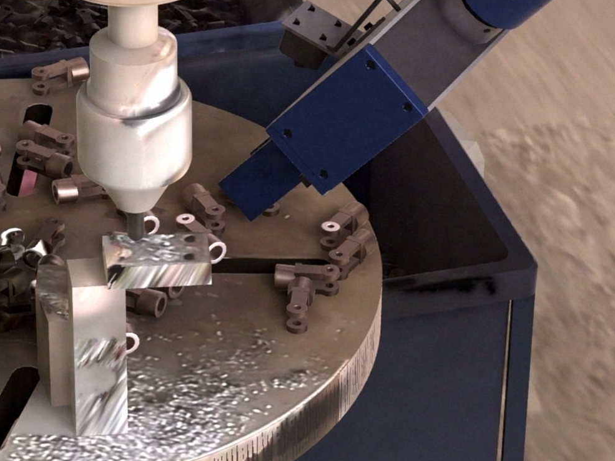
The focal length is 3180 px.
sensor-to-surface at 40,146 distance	1.7m
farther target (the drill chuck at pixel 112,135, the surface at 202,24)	the surface at 202,24
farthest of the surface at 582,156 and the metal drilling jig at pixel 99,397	the surface at 582,156
